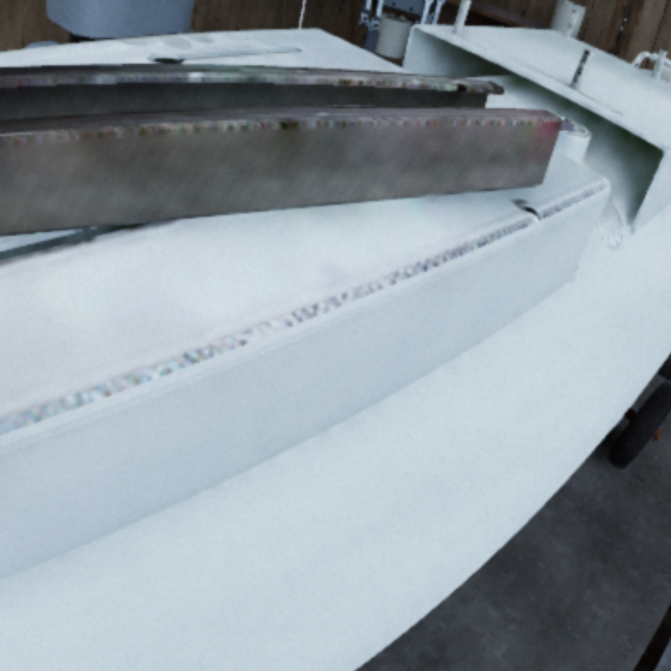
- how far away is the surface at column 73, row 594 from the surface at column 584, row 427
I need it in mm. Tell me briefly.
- Roughly 226 millimeters.
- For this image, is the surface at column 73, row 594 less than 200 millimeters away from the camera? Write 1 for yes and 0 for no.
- 1
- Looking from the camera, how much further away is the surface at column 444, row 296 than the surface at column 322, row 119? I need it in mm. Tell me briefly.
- 26 millimeters.
